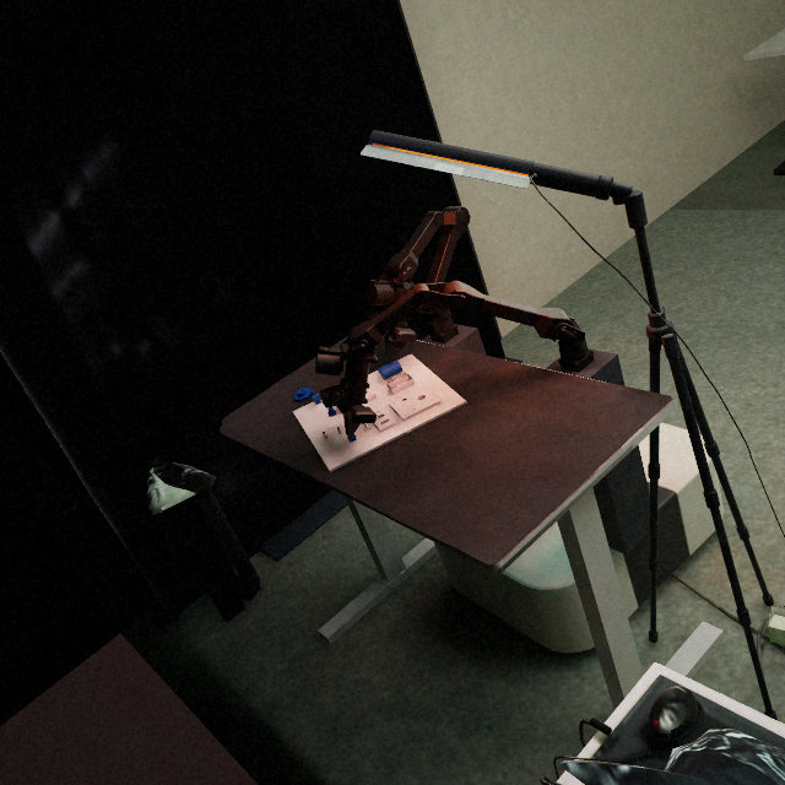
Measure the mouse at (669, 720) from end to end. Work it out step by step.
Physical span ≈ 9.4 cm
Edges: (660, 739), (685, 688)
Span in pixels = √((685 - 660)² + (739 - 688)²) = 57 px
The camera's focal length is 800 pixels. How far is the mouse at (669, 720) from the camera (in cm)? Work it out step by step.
Depth = focal length · physical span / span in pixels = 800 · 9.4 / 57 = 131.9 cm
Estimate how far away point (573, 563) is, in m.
1.794
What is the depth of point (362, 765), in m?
2.248
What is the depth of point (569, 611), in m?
2.208
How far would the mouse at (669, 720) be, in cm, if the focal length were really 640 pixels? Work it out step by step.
Depth = focal length · physical span / span in pixels = 640 · 9.4 / 57 = 105.5 cm
